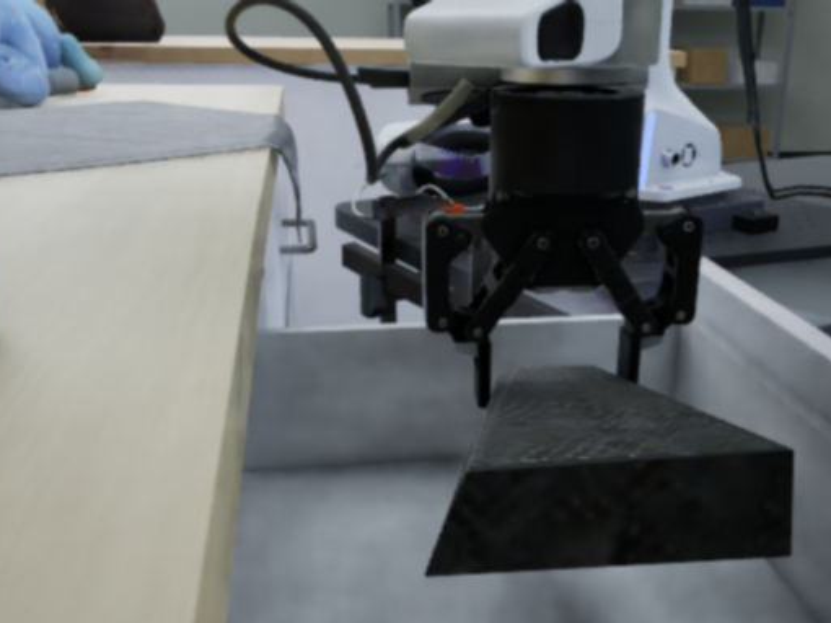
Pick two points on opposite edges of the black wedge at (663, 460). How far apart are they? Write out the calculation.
True size ≈ 12.8 cm
Edges: (463, 472), (793, 453)
Apparent size = √((793 - 463)² + (472 - 453)²) = 331 px
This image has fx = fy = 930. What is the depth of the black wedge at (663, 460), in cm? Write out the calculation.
Distance from the camera = focal length · true size / apparent size = 930 · 12.8 / 331 = 36.0 cm
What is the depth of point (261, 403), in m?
0.569
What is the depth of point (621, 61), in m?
0.414
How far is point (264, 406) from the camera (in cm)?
57.0
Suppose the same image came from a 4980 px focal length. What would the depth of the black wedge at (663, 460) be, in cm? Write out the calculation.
Distance from the camera = focal length · true size / apparent size = 4980 · 12.8 / 331 = 192.6 cm
